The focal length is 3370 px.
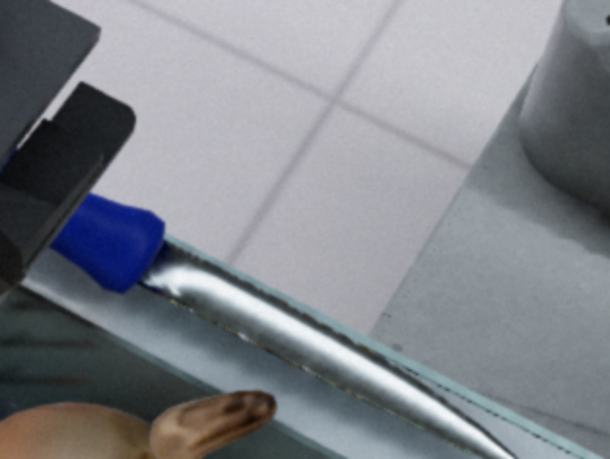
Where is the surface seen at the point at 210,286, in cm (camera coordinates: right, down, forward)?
(-2.9, 1.8, 103.4)

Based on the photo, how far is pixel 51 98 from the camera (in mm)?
897

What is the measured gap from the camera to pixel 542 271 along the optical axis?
5.796 ft

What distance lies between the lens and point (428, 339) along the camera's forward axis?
5.672 ft

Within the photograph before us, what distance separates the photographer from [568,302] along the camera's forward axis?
1.757m

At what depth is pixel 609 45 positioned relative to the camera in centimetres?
170.9

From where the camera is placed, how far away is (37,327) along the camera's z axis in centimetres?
104.5

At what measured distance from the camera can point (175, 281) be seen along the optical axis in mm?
1033

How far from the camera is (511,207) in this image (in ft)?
5.864

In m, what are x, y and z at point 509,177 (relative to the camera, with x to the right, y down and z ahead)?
(0.109, -0.027, 1.798)

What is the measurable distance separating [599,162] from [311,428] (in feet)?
2.512
